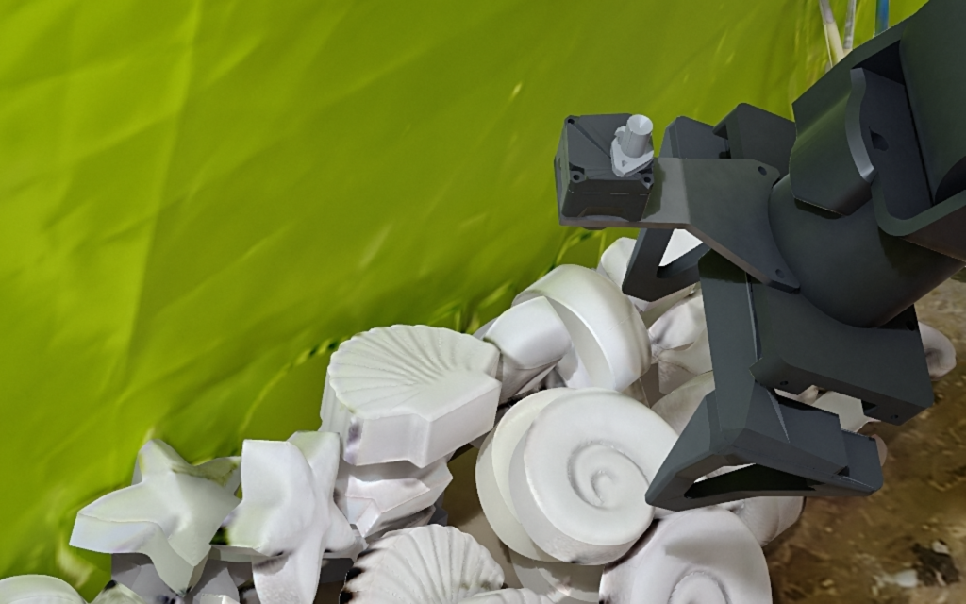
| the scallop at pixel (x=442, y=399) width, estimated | 6.8 centimeters |
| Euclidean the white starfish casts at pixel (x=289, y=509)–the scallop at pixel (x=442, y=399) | 7.7 centimeters |
